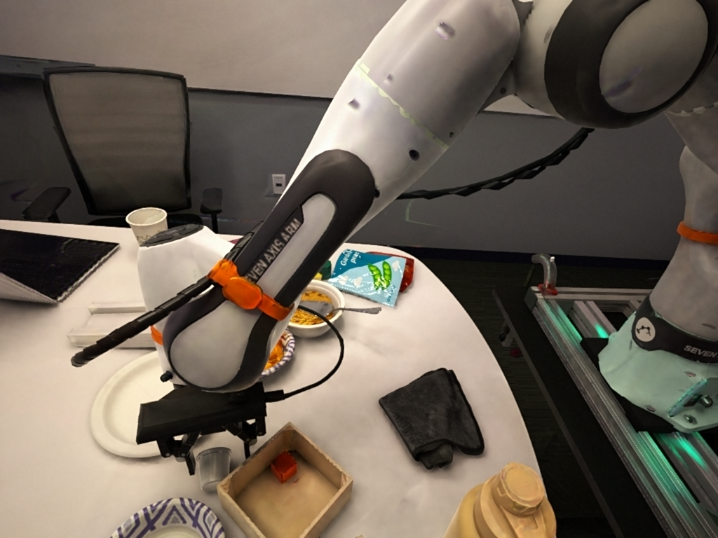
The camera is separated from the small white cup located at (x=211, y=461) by 572 mm.
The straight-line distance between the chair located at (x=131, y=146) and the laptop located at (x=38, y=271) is 902 mm.
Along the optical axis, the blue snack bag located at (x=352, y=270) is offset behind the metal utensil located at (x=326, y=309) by 143 mm.
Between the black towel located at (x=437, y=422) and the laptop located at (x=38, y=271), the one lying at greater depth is the laptop.
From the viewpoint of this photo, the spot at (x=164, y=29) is 1712 mm away.
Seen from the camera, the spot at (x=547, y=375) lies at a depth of 685 mm.
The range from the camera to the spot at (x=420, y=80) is 297 mm.
